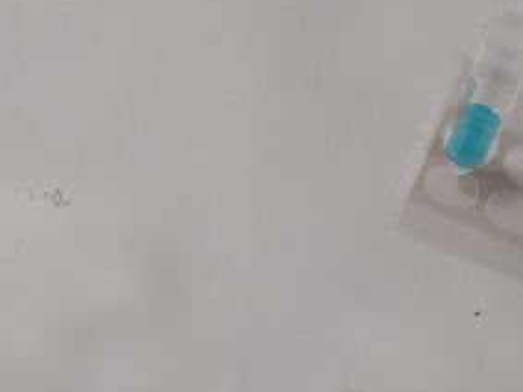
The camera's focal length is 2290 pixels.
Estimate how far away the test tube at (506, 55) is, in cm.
126.5
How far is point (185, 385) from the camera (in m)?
1.165
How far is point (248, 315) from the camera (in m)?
1.206
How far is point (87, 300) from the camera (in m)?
1.186
